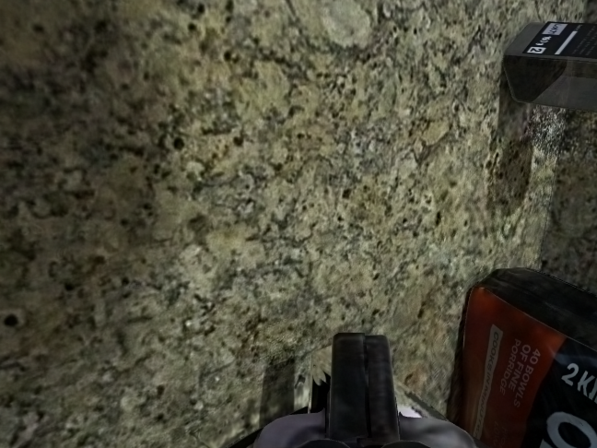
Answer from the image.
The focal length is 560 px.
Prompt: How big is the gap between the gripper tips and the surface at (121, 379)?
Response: 244mm.

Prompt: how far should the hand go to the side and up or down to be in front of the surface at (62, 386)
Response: Left: 158mm; down: 105mm.

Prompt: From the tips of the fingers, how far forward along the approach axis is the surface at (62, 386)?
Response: 147mm.

